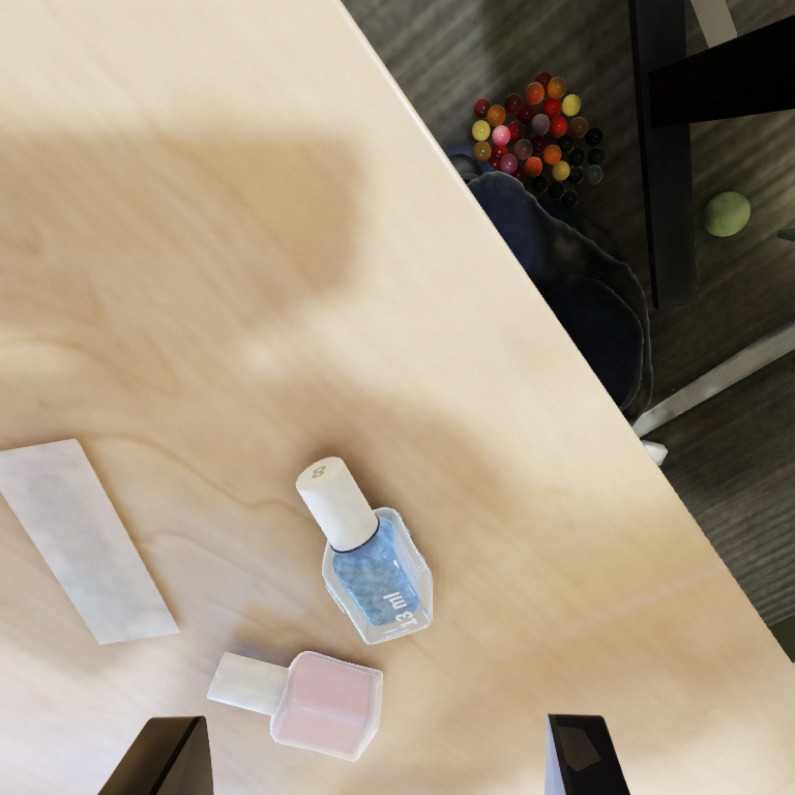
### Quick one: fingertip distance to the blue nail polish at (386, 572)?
10.1 cm

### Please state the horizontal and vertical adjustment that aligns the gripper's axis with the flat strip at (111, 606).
Left 12.5 cm, down 5.8 cm

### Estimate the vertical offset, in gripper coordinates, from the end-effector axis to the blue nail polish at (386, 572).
Down 2.7 cm

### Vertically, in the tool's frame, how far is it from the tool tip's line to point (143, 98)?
Up 11.6 cm

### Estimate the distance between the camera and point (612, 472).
19.6 cm

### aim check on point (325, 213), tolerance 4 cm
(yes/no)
No

